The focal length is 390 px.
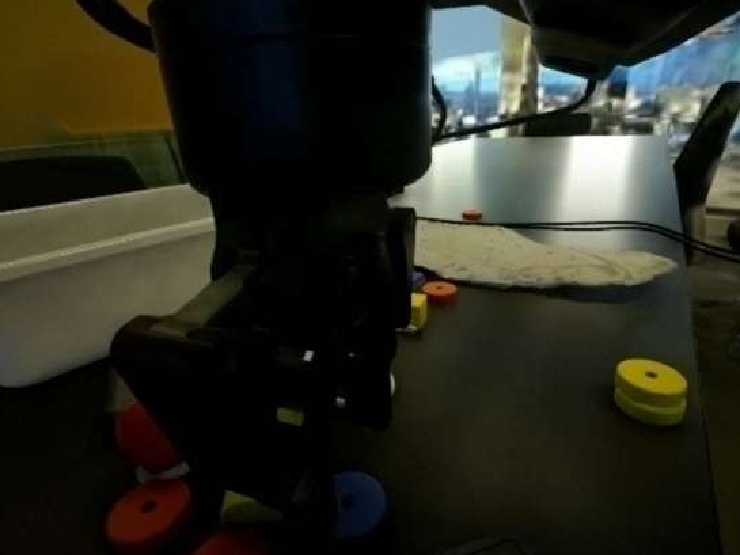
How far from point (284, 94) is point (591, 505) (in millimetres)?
220

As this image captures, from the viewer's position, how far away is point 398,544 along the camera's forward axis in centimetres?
17.6

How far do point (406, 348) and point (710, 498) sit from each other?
201 millimetres

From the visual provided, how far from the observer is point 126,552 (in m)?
0.17

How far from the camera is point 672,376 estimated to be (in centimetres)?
23.8

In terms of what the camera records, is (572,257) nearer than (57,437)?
No

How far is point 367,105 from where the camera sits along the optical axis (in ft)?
0.30

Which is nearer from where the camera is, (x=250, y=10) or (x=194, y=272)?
(x=250, y=10)

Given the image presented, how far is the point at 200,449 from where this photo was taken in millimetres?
97

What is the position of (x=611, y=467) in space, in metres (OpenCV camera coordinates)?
(0.129, 0.101, 0.207)

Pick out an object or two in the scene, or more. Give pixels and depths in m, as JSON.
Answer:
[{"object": "yellow disc", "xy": [674, 418], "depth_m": 0.228}, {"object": "long white slab", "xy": [466, 261], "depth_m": 0.457}, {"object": "red disc", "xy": [133, 521], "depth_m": 0.182}]

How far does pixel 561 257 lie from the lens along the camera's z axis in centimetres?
42.4

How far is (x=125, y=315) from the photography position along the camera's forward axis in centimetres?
33.7

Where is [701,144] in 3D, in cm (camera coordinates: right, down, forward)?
(108.4, -43.4, 128.9)

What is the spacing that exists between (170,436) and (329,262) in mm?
62

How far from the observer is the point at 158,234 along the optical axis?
0.32 metres

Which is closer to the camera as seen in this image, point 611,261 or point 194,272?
point 194,272

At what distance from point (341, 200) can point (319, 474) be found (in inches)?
3.60
